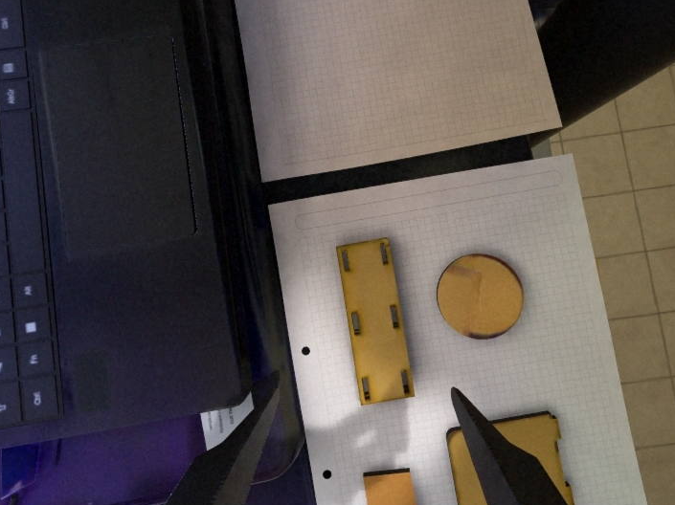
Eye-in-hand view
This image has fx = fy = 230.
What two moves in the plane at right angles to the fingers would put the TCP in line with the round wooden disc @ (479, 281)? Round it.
8 centimeters to the right and 3 centimeters up, then it's aligned.
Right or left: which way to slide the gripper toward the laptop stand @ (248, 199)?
Should be left.
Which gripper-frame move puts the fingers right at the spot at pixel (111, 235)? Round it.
Shift 14 centimeters to the left, 7 centimeters up and 3 centimeters forward.
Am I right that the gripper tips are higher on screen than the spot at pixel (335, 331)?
No.
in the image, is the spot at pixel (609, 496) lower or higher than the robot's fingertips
The spot at pixel (609, 496) is lower in the image.
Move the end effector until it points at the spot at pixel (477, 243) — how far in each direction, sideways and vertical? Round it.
8 centimeters to the right and 6 centimeters up should do it.
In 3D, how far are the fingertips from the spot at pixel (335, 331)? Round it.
Looks like 5 centimeters.
